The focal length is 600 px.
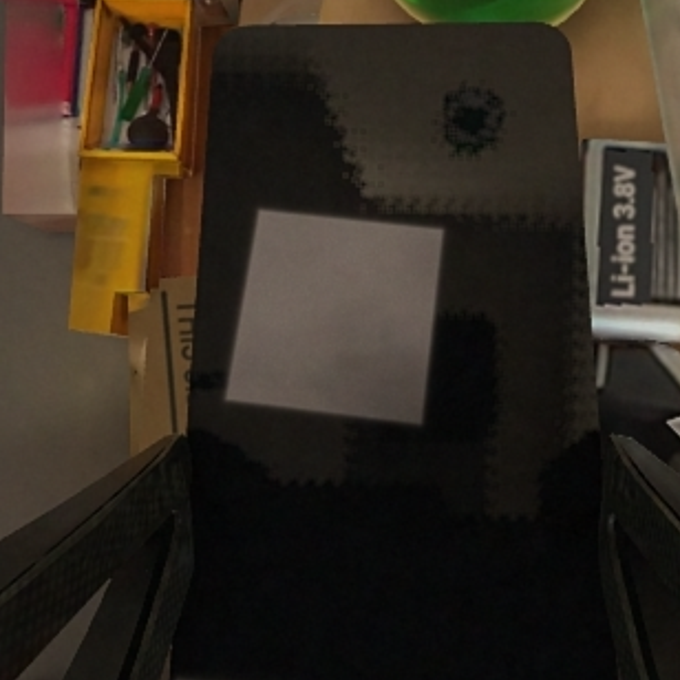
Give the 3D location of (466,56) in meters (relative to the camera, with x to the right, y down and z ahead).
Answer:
(0.026, -0.057, 0.110)

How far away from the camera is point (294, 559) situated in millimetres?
110

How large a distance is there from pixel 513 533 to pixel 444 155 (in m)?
0.068

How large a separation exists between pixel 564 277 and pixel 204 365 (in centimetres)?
6.7

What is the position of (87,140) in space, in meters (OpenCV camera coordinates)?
(-0.324, -0.269, 0.799)

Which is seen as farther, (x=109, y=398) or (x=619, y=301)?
(x=109, y=398)

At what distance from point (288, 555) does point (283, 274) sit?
0.048 metres

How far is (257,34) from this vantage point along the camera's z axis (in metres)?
0.116

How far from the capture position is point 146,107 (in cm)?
83.0

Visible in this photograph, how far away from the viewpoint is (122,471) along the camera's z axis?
96mm

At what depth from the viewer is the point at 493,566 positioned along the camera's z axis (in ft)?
0.347

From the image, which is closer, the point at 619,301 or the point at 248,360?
the point at 248,360

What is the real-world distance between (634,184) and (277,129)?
9.0 cm

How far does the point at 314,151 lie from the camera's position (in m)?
0.113

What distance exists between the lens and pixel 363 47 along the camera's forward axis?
113mm

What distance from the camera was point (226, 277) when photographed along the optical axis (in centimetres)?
11.4
